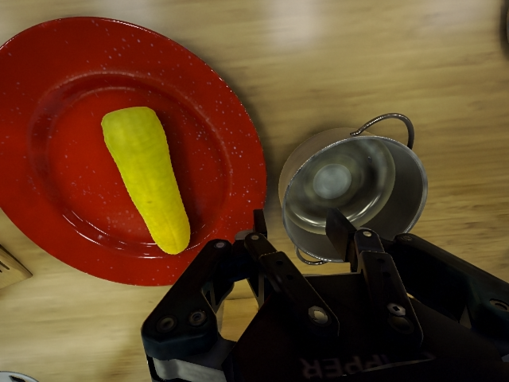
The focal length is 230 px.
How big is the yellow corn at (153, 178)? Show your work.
Real size ≈ 14.0 cm
Edges: (121, 109), (186, 247)
Size in the image = sqrt((186 - 121)^2 + (247 - 109)^2) = 153 px
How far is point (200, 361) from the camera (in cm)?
7.1
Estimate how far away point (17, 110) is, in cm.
19.0
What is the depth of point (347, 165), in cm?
23.4
